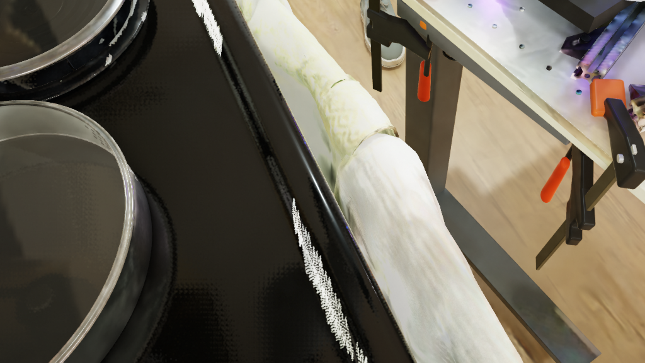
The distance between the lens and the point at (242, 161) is 32.8 cm.
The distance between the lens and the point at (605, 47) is 52.5 cm.
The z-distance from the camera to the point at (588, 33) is 52.9 cm.
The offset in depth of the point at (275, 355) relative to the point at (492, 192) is -103.1 cm.
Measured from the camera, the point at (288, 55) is 46.2 cm away.
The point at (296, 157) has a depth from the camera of 31.5 cm.
